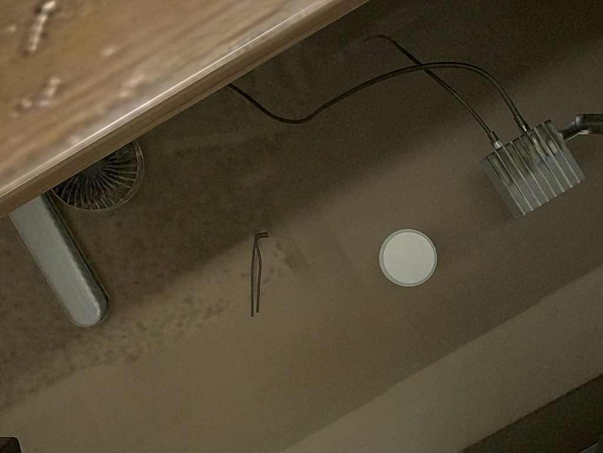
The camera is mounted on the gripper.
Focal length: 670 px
(1) Determine whether the spot at pixel x=247, y=44 is positioned to the right of the gripper in the frame. Write 1 for yes and 0 for no.
Solution: 0
(2) With a tolerance of 3cm, is the gripper pointed at the spot at pixel x=158, y=11? Write 1 for yes and 0 for no.
Solution: 0
(3) Teleop check — nudging the hand 37cm forward, would it still be short of the spot at pixel x=89, y=112? Write 1 for yes and 0 for no.
Solution: 0
(4) From the fingertips, how far forward (along the gripper axis) is the spot at pixel x=158, y=11? (Unit: cm)
Solution: 19.7cm
(5) Suppose you drive the end effector forward by 10cm. Would you still come up short of the spot at pixel x=247, y=44? Write 1 for yes and 0 for no.
Solution: 1
(6) Estimate the left/right move needed to align the gripper with the spot at pixel x=89, y=112. (Unit: cm)
Solution: Left: 8.4cm
